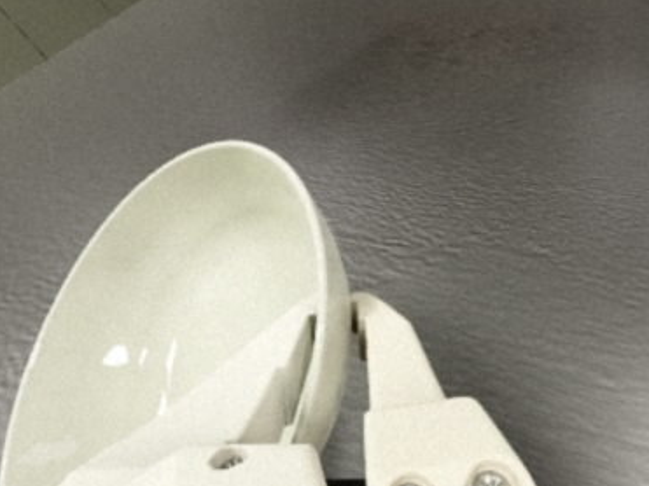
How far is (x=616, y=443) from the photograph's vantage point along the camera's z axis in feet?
0.454

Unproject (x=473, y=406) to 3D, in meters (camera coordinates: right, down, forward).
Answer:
(0.024, 0.024, 0.062)

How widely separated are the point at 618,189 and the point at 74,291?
259 mm

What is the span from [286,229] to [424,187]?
9.9cm

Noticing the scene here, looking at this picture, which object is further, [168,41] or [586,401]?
[168,41]

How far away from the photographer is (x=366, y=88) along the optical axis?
0.303 m

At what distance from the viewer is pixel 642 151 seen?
0.192 meters

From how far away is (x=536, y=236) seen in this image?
18.9 centimetres

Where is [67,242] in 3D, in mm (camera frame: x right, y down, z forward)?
(-155, -6, 299)

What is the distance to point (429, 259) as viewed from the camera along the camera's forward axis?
0.204 m

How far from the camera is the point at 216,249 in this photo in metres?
0.194

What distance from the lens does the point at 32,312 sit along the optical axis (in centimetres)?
27.2

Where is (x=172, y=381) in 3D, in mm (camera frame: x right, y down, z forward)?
(-57, 53, 191)

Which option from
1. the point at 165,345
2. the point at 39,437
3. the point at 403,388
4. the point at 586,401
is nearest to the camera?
the point at 403,388

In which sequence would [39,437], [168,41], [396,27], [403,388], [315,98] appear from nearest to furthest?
[403,388]
[39,437]
[315,98]
[396,27]
[168,41]

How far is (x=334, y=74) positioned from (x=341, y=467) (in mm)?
278

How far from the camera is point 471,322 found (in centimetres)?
18.0

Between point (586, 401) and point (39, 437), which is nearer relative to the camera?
point (586, 401)

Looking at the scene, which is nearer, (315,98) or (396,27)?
(315,98)

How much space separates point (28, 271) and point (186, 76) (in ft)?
0.677

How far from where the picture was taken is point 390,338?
99 mm

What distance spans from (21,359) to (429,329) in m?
0.209

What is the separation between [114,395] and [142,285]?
0.042 metres
